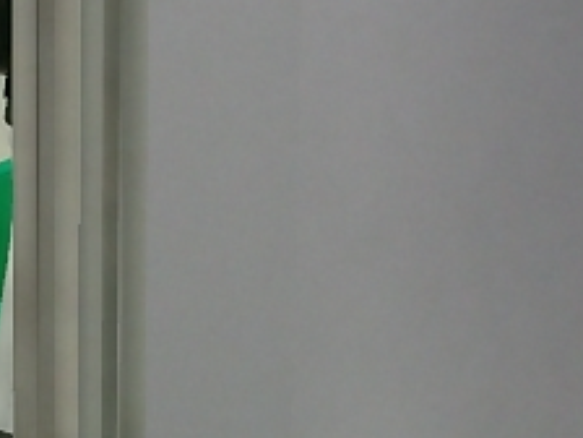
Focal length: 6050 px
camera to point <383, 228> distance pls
1.95 m.
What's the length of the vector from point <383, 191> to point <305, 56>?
0.07 m.
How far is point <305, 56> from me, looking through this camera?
1.89 m.
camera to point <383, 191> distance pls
1.94 m.
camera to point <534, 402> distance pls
2.05 m.
